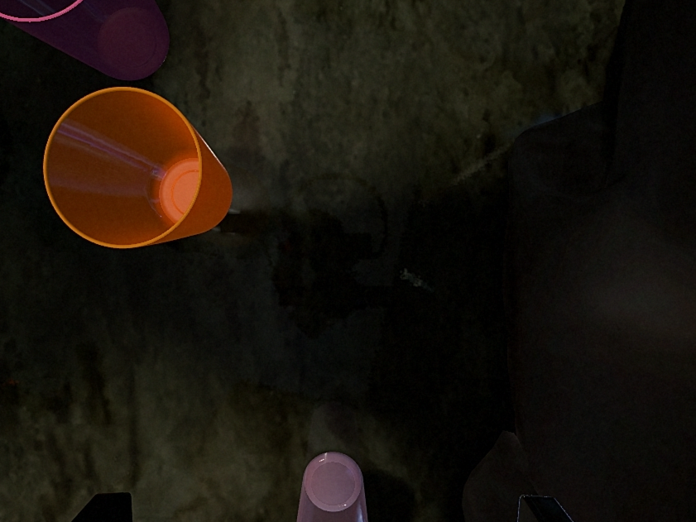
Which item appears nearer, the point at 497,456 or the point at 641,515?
the point at 641,515

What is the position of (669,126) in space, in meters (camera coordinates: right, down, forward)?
(0.157, -0.068, 0.179)

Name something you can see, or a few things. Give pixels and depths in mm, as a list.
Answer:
- orange cup [171,179]: 238 mm
- clear jar [334,481]: 221 mm

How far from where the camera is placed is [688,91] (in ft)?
0.593

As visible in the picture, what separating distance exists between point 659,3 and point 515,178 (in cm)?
11.2

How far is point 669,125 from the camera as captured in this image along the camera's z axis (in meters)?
0.179

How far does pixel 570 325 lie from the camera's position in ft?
0.712

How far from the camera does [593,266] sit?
0.199 metres

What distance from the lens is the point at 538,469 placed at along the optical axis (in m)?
0.228

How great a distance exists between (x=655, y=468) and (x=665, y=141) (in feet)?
0.580

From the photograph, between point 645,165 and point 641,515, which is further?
point 641,515

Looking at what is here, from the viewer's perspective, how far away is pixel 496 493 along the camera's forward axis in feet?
0.816

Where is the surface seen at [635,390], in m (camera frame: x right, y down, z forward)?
(0.164, 0.074, 0.214)

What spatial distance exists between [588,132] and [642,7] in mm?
68

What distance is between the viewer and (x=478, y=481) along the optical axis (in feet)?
0.815

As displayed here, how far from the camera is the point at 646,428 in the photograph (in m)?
0.211

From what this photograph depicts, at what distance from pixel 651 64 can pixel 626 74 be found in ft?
0.042
